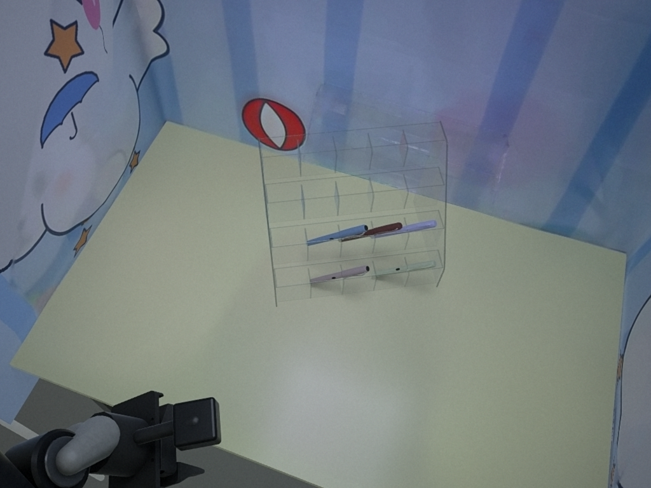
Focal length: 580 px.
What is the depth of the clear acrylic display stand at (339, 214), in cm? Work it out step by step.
Real span ≈ 32.4 cm
Endpoints: (267, 222), (446, 204)
Apparent span = sqrt((446 - 267)^2 + (222 - 204)^2) = 180 px
Depth = focal length * real span / apparent span = 580 * 32.4 / 180 = 104.4 cm
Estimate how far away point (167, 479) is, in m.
0.586
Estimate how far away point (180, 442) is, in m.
0.538
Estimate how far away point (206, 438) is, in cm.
53.8
